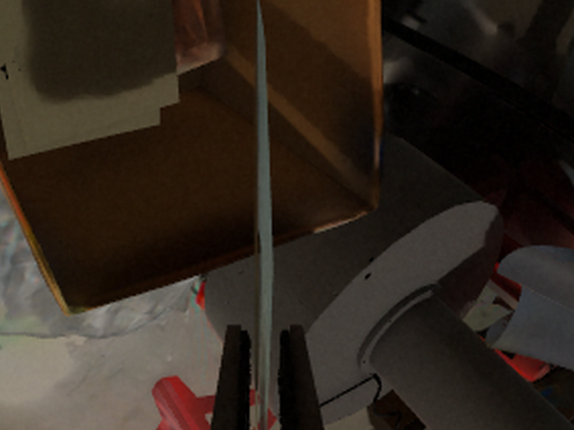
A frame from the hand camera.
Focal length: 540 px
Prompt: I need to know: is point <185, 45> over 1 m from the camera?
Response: no

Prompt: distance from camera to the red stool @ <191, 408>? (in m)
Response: around 1.023 m

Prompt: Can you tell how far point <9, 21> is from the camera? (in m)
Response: around 0.402 m

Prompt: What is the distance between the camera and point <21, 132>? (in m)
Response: around 0.473 m

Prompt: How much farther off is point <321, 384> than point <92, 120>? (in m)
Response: around 0.317 m

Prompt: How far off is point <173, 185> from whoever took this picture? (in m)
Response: around 0.521 m

